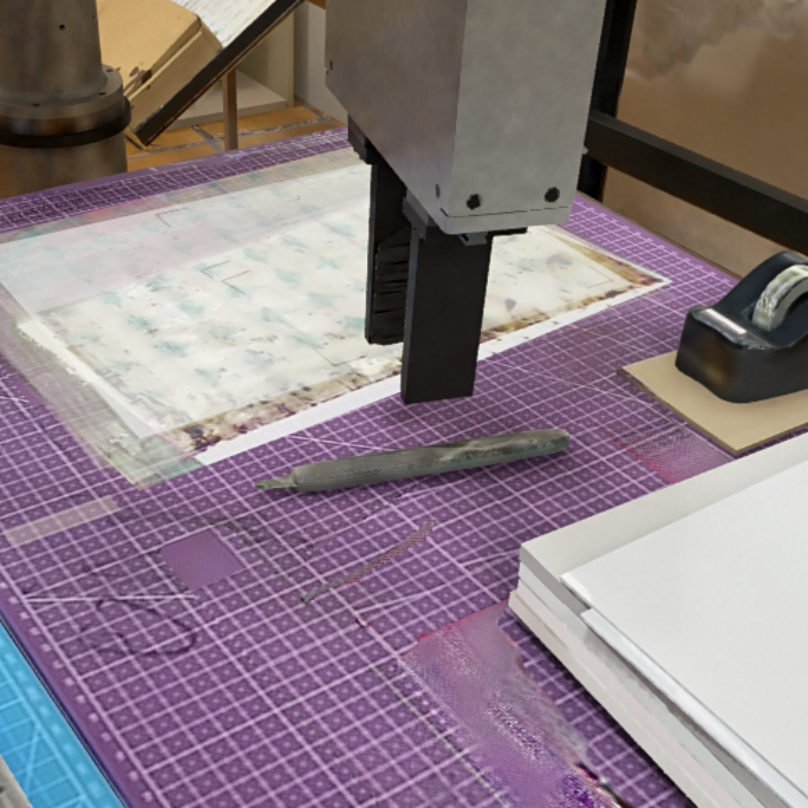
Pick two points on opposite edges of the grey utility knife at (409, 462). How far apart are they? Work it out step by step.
Physical size ≈ 14.2 cm
Edge pixels: (255, 486), (569, 438)
Size in the image = √((569 − 255)² + (486 − 438)²) = 318 px
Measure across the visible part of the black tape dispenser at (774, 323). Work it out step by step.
Physical size ≈ 6.7 cm
Edge pixels: (755, 267), (798, 390)
Size in the image = √((798 − 755)² + (390 − 267)²) = 130 px
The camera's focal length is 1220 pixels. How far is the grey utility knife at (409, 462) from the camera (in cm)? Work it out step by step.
Depth = focal length × physical size ÷ size in the image = 1220 × 14.2 ÷ 318 = 54.5 cm
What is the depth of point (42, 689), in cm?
42.2
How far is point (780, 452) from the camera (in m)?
0.487
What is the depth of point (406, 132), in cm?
40.5
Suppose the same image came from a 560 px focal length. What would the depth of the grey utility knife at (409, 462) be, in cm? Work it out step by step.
Depth = focal length × physical size ÷ size in the image = 560 × 14.2 ÷ 318 = 25.0 cm
